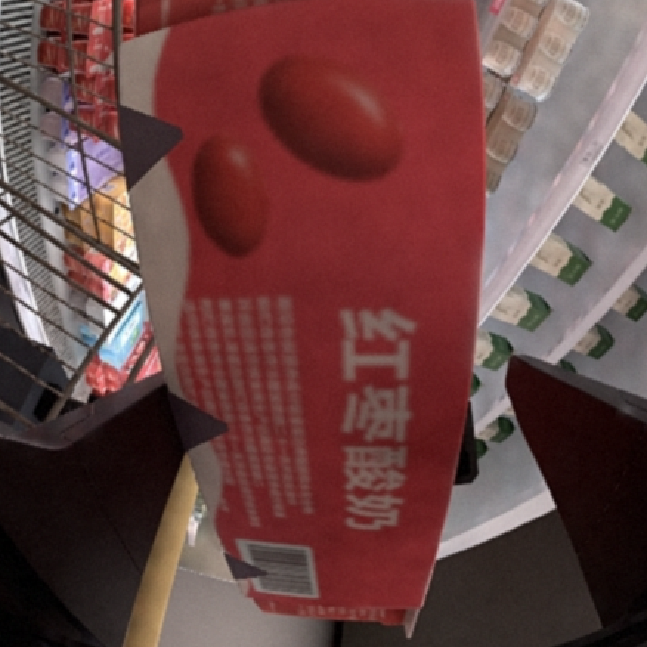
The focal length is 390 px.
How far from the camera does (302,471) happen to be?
0.085 meters

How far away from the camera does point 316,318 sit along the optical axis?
0.231 ft

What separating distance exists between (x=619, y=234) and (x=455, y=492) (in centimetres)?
133.5

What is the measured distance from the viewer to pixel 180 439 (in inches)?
3.45

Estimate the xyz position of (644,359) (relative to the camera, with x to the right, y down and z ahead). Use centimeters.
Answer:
(92.5, 9.8, 84.5)

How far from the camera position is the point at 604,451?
2.35 inches

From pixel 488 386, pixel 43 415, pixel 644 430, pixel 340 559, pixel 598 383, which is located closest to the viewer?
pixel 644 430

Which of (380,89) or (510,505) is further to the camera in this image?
(510,505)

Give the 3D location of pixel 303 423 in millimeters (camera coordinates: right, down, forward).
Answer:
(-4, 21, 80)

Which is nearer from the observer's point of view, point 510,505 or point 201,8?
point 201,8

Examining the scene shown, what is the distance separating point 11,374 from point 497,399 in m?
1.185

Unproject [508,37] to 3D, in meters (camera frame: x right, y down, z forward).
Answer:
(0.293, -0.458, 0.451)

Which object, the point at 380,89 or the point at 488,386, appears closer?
the point at 380,89

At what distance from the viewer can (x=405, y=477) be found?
8.2 centimetres

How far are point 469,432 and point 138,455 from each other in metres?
0.224

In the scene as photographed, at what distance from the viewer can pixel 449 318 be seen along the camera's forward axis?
2.64 inches

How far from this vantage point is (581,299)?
82.7cm

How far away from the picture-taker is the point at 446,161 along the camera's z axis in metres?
0.057

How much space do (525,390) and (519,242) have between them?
69.7cm

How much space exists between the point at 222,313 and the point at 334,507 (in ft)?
0.180

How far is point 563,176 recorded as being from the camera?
1.865 ft

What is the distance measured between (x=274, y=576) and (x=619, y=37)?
903 millimetres

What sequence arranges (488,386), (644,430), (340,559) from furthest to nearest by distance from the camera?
(488,386) > (340,559) > (644,430)
